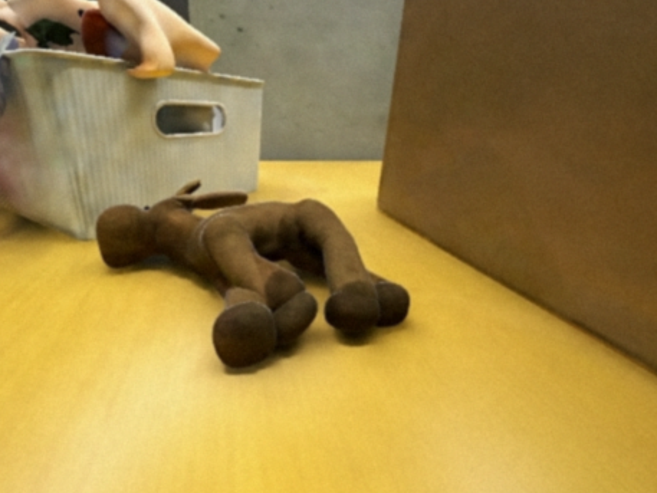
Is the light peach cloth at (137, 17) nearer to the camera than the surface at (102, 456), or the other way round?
The surface at (102, 456).

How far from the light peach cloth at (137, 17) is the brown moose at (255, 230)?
218 mm.

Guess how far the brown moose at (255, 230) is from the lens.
214 mm.

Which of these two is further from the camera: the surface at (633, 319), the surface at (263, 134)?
The surface at (263, 134).

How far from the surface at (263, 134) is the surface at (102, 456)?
727 mm.

